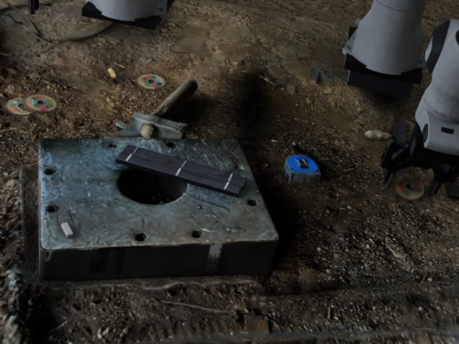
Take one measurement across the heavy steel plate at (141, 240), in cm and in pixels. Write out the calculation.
True size ≈ 35.4 cm
Edge pixels: (38, 209), (267, 209)
Size in pixels = 267 − 38 = 229 px
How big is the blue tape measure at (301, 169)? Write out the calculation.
True size ≈ 6.5 cm
Edge pixels: (284, 169), (318, 169)
Size in pixels = 318 − 284 = 34 px
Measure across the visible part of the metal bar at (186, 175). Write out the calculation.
True size ≈ 21.4 cm
Edge pixels: (117, 156), (240, 191)
Size in pixels = √((240 − 117)² + (191 − 156)²) = 128 px
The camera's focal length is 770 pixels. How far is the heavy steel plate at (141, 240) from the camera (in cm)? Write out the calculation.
Distance = focal length × true size / size in pixels = 770 × 35.4 / 229 = 119.0 cm
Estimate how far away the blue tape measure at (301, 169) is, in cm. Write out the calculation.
Distance = focal length × true size / size in pixels = 770 × 6.5 / 34 = 147.2 cm
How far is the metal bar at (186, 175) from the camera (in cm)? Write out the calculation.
Distance = focal length × true size / size in pixels = 770 × 21.4 / 128 = 128.7 cm
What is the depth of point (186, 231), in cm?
115.1
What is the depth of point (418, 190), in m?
1.449
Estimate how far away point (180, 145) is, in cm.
134.4
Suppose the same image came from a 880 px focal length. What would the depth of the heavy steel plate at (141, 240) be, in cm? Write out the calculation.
Distance = focal length × true size / size in pixels = 880 × 35.4 / 229 = 136.0 cm
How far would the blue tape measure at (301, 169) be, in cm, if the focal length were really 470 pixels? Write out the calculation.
Distance = focal length × true size / size in pixels = 470 × 6.5 / 34 = 89.9 cm
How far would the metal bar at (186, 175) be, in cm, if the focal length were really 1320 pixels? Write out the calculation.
Distance = focal length × true size / size in pixels = 1320 × 21.4 / 128 = 220.7 cm
